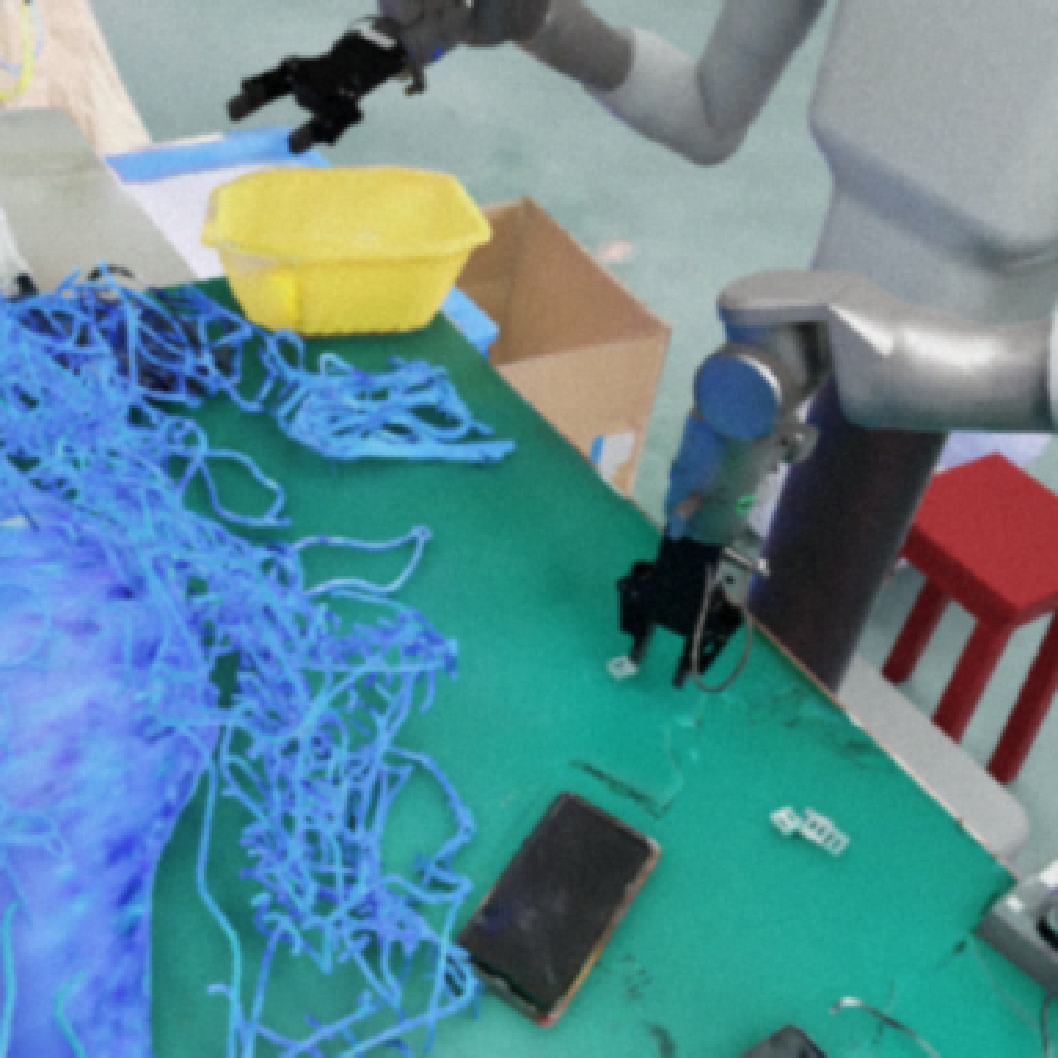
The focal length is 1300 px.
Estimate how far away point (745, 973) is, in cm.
83.8
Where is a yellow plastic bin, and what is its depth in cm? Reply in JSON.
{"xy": [356, 219], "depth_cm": 143.1}
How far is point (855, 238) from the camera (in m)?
1.100
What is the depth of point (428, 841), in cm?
88.8
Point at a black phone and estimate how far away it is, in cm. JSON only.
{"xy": [524, 962], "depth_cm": 81.4}
